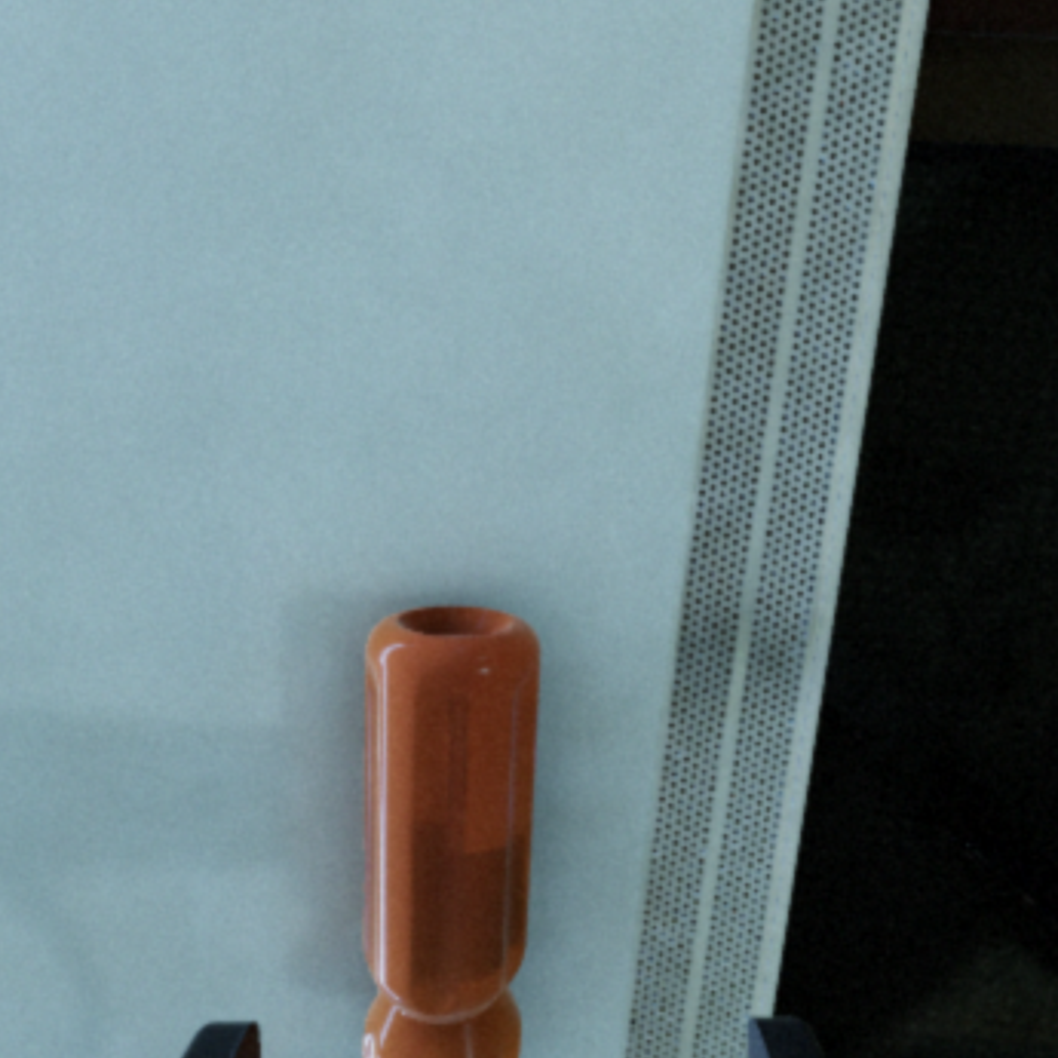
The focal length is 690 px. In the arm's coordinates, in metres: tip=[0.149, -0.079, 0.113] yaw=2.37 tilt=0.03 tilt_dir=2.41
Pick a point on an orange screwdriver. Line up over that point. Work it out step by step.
Orange screwdriver: at (430, 1022)
Going straight down, the gripper lands at: (509, 908)
Gap right in the image ≈ -0.014 m
Gap up in the image ≈ -0.019 m
Image right, in the arm's axes = (cos(yaw), sin(yaw)) = (cos(2.37), sin(2.37)) = (-0.717, 0.697)
Image up, in the arm's axes = (-sin(yaw), cos(yaw)) = (-0.697, -0.717)
Move = gap right * image right + gap up * image up = -0.014 * (-0.717, 0.697) + (-0.019) * (-0.697, -0.717) = (0.023, 0.004) m
Goal = tip + move = (0.149, -0.079) + (0.023, 0.004) = (0.172, -0.075) m
Distance to move = sqrt(0.023^2 + 0.004^2) = 0.023 m
Lined up before moving (within 0.02 m)? 0.023 >= 0.02, so no
